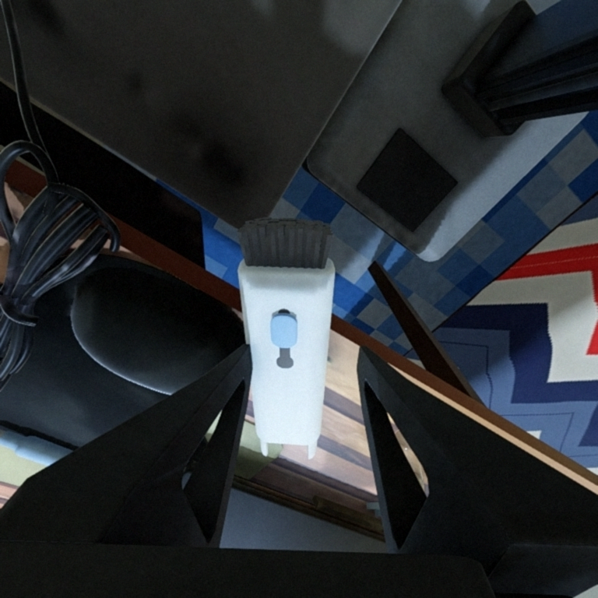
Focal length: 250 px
depth reading for the white cleaning brush near (276, 335): 10.2 cm
depth reading for the spot at pixel (276, 519): 18.4 cm
depth reading for the bundled black cord near (12, 314): 9.5 cm
depth reading for the spot at pixel (77, 88): 23.5 cm
depth reading for the spot at pixel (143, 379): 12.4 cm
